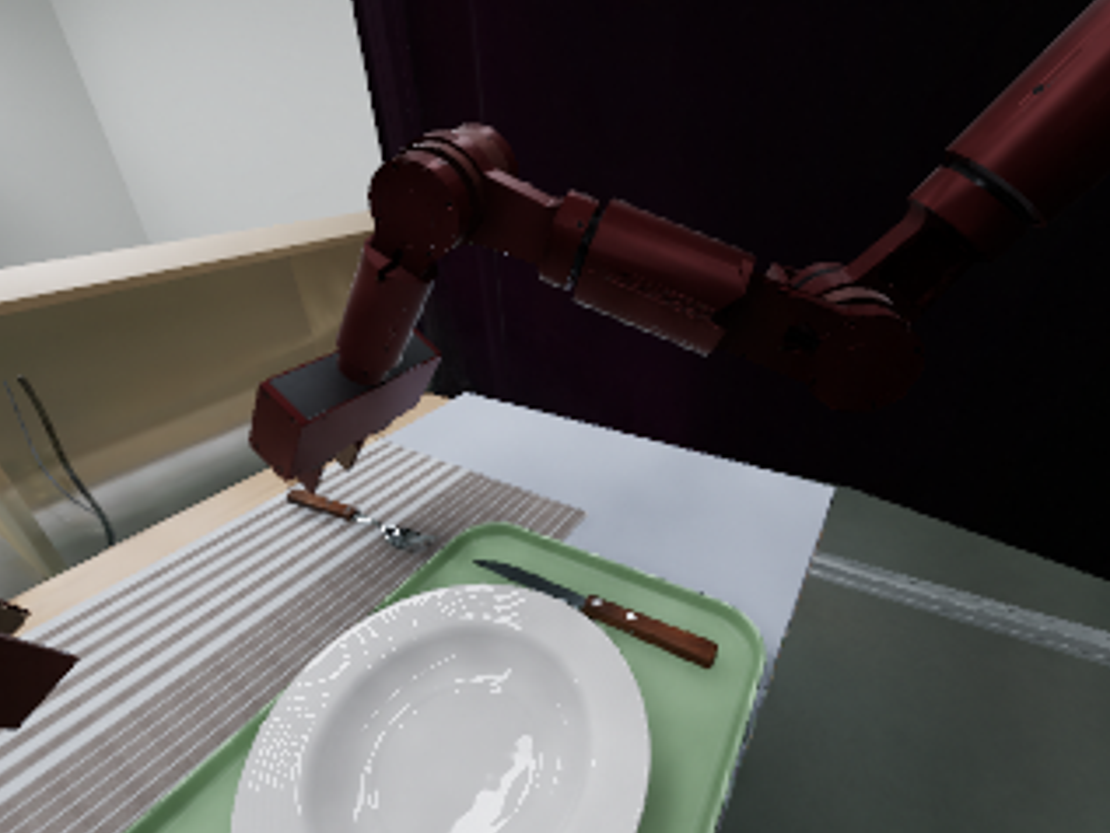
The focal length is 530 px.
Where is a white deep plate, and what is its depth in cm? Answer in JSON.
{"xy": [421, 796], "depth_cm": 29.0}
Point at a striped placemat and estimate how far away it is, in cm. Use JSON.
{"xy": [292, 572], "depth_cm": 46.5}
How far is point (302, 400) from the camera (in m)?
0.36
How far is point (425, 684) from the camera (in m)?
0.35
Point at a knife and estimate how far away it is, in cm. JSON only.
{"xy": [677, 638], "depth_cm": 36.6}
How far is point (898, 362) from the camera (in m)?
0.32
